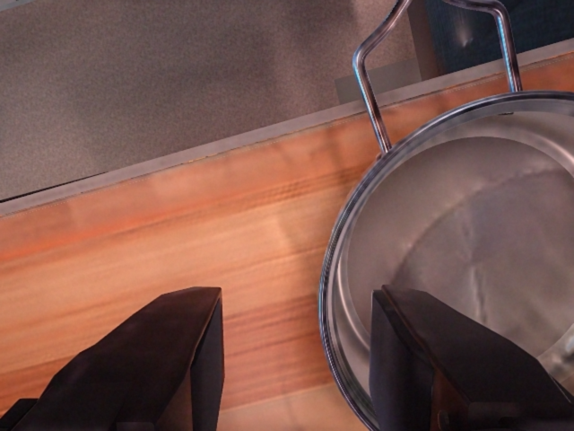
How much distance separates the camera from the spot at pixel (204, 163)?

The distance between the lens and the spot at pixel (204, 163) is 14 cm.

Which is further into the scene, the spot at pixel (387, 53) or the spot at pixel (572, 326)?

Of the spot at pixel (387, 53) and the spot at pixel (572, 326), the more distant from the viewpoint is the spot at pixel (387, 53).

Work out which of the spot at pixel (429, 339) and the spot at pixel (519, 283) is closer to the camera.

Weighing the spot at pixel (429, 339) against the spot at pixel (519, 283) for camera distance, the nearer is the spot at pixel (429, 339).

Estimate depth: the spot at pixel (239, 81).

The distance from the camera to the spot at pixel (239, 81) is 63 cm.

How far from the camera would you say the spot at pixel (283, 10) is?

The depth of the spot at pixel (283, 10) is 61 cm.

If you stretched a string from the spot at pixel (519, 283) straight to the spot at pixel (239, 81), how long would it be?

As the crow flies, the spot at pixel (519, 283) to the spot at pixel (239, 81) is 54 cm.

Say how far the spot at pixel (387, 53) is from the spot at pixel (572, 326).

The spot at pixel (387, 53) and the spot at pixel (572, 326) are 54 cm apart.

